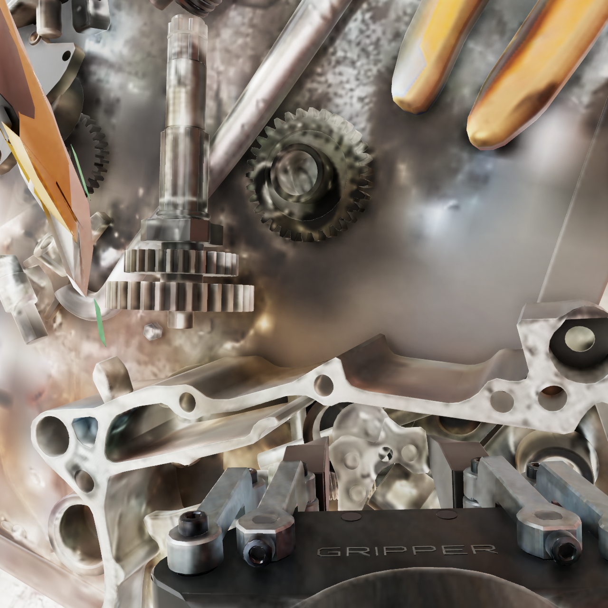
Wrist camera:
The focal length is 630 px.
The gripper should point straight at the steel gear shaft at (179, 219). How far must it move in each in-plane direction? 79 millimetres left; 83 millimetres up.
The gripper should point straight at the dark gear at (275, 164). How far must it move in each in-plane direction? 41 millimetres left; 106 millimetres up.
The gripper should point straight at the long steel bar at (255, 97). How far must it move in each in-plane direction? 49 millimetres left; 134 millimetres up.
